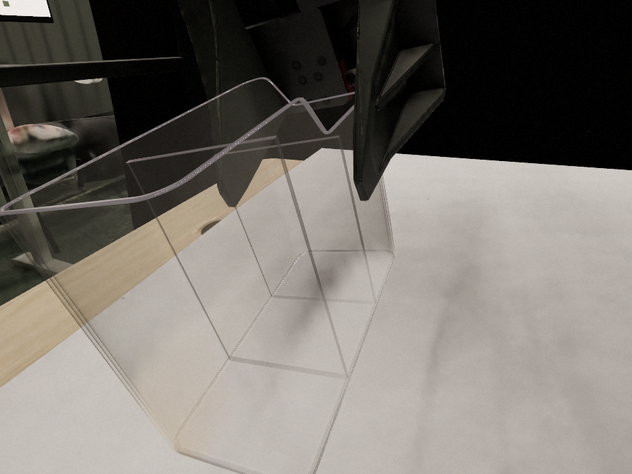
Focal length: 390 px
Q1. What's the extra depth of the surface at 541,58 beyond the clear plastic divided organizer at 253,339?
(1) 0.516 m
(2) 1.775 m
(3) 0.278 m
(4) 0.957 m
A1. (4) 0.957 m

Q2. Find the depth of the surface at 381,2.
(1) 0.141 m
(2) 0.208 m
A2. (1) 0.141 m

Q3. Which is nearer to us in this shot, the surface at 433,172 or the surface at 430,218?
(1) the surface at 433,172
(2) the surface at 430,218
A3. (2) the surface at 430,218

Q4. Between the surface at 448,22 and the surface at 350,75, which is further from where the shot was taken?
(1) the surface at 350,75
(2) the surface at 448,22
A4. (2) the surface at 448,22

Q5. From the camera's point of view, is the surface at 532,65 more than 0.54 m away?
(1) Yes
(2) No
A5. (1) Yes

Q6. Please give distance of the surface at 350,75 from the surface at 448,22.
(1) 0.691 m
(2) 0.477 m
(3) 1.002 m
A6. (3) 1.002 m

